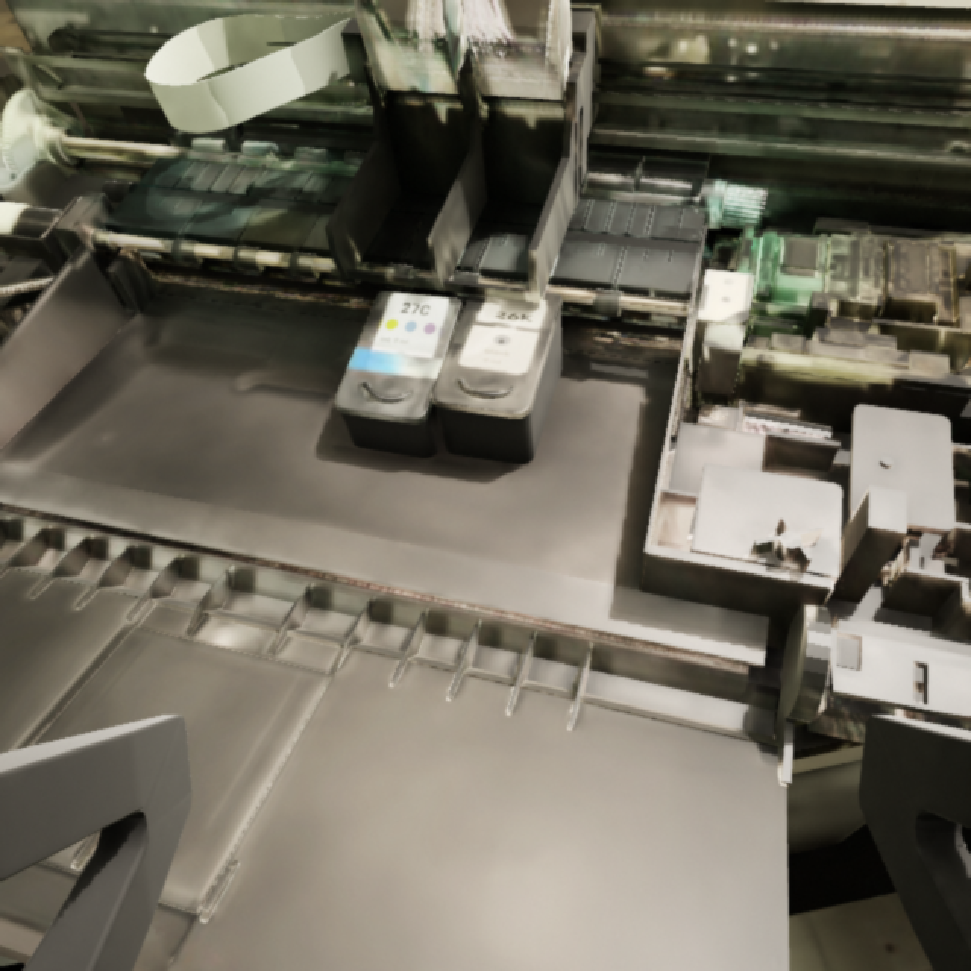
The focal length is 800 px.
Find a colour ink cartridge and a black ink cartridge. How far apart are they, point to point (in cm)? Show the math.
Colour ink cartridge: at (399, 372), depth ≈ 27.2 cm
Black ink cartridge: at (519, 360), depth ≈ 26.6 cm
Difference across the image ≈ 4.0 cm
Depth difference = 27.2 - 26.6 = 0.6 cm
Total distance = √(difference across the image² + depth difference²) = √(4.0² + 0.6²) = 4.0 cm
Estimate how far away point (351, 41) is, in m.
0.287
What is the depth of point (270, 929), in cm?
17.7
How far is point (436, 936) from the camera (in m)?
0.176
